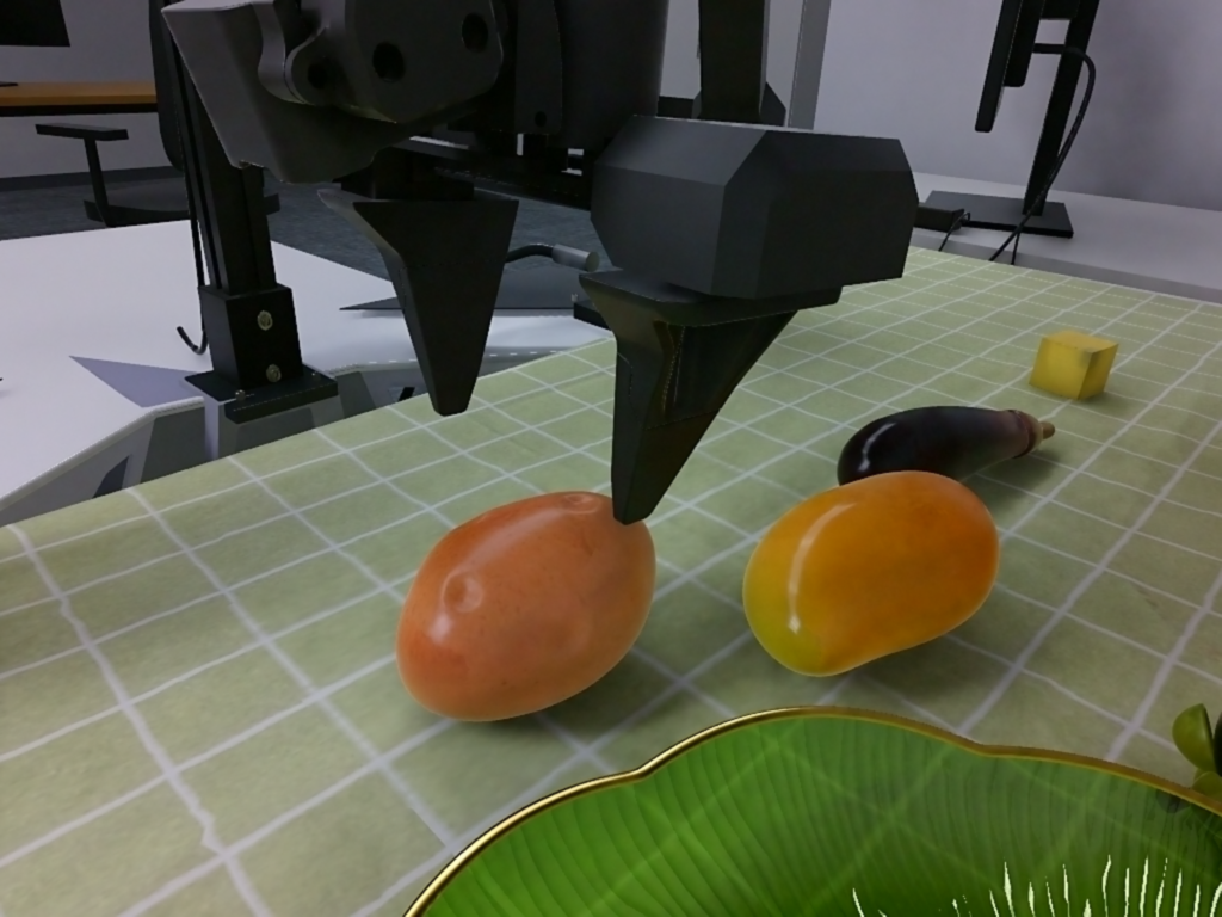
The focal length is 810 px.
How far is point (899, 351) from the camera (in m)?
0.606
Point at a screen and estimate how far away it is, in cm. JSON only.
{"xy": [1016, 25], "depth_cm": 84.9}
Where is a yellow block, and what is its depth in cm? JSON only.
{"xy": [1068, 363], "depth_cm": 52.8}
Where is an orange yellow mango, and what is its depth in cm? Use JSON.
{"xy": [903, 594], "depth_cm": 26.2}
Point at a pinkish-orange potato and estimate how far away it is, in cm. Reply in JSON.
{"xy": [474, 634], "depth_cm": 23.3}
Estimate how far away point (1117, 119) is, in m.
1.309
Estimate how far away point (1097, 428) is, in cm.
49.3
